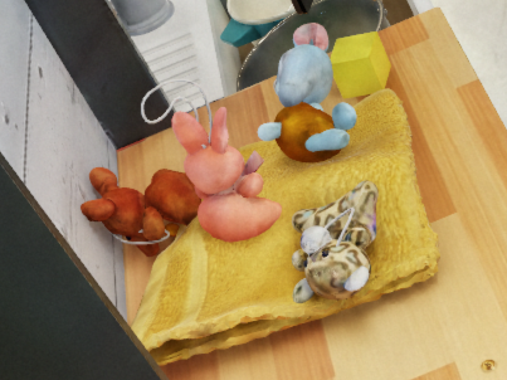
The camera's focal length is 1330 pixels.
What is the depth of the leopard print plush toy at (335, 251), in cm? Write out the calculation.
Real size ≈ 5.5 cm
Edge pixels: (335, 201), (335, 299)
Size in the image = 299 - 201 = 98 px
Depth = focal length * real size / size in the image = 1330 * 5.5 / 98 = 74.6 cm
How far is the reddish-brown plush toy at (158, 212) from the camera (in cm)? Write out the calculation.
Real size ≈ 5.6 cm
Edge pixels: (101, 197), (191, 221)
Size in the image = sqrt((191 - 101)^2 + (221 - 197)^2) = 93 px
Depth = focal length * real size / size in the image = 1330 * 5.6 / 93 = 80.1 cm
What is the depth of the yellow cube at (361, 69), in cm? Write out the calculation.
Real size ≈ 4.0 cm
Edge pixels: (355, 35), (366, 94)
Size in the image = sqrt((366 - 355)^2 + (94 - 35)^2) = 60 px
Depth = focal length * real size / size in the image = 1330 * 4.0 / 60 = 88.7 cm
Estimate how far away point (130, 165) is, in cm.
91.4
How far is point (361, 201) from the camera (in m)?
0.711
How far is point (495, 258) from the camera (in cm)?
71.0
